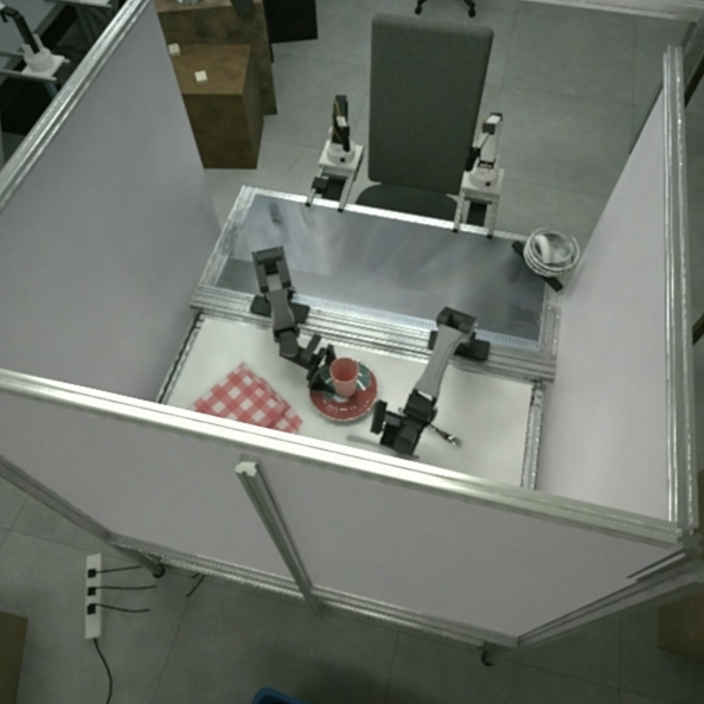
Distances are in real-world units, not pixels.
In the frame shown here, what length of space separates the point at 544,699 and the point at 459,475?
1782mm

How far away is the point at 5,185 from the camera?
44.98 inches

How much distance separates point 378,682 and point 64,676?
1.133 m

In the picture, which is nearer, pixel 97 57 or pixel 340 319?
pixel 97 57

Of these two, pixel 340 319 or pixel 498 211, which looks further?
pixel 498 211

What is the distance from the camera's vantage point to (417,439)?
1.599 meters

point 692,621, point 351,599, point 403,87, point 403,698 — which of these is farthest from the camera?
point 403,87

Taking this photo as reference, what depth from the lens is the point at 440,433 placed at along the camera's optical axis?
1871 millimetres

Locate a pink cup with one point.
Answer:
(350, 370)

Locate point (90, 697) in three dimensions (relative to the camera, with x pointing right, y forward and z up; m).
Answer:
(-0.928, 2.218, -1.227)

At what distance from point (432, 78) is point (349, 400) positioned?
4.186 feet

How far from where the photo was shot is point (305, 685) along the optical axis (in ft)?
7.294

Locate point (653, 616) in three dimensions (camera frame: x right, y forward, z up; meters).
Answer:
(1.129, 2.313, -0.991)

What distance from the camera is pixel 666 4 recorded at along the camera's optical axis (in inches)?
49.31

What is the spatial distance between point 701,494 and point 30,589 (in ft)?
8.326

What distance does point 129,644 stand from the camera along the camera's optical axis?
2301 mm

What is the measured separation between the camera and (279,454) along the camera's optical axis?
89.4cm

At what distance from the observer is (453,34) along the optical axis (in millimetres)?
2156
